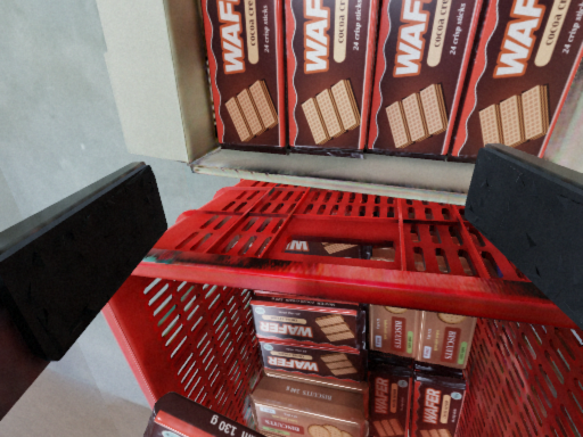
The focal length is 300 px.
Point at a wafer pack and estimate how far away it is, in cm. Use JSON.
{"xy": [334, 35], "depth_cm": 28.1}
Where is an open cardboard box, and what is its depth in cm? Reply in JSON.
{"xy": [142, 87], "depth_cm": 30.3}
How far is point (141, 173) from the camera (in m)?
0.085
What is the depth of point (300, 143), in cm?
34.0
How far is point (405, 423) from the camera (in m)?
0.589
